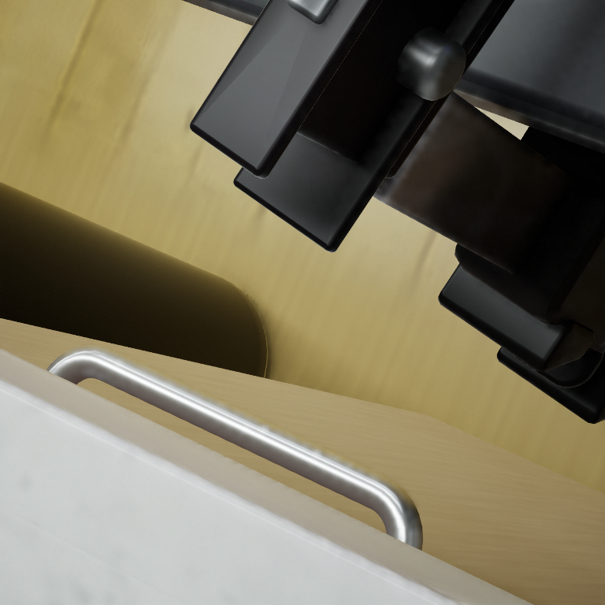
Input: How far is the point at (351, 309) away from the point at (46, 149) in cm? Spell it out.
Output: twenty-five centimetres
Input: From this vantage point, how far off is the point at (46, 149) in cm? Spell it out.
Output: one hundred thirty-nine centimetres
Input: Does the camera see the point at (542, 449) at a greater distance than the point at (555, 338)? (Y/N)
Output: Y
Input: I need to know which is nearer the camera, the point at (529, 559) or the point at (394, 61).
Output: the point at (394, 61)
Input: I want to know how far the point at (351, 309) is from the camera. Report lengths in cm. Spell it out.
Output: one hundred twenty-eight centimetres
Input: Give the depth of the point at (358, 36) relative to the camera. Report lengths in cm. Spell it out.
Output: twenty-six centimetres
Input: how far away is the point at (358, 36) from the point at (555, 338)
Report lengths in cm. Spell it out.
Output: ten centimetres
